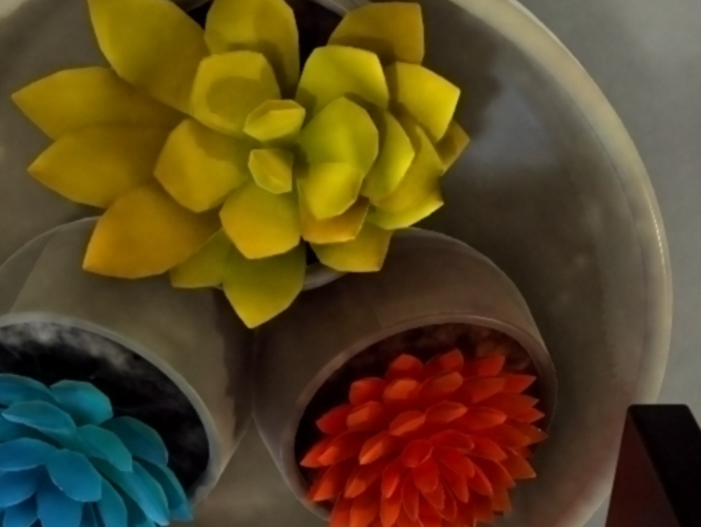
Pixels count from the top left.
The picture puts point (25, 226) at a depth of 22.7 cm.
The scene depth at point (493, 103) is 21.2 cm.
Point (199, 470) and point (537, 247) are 8.6 cm apart.
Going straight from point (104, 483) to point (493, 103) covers 10.7 cm.
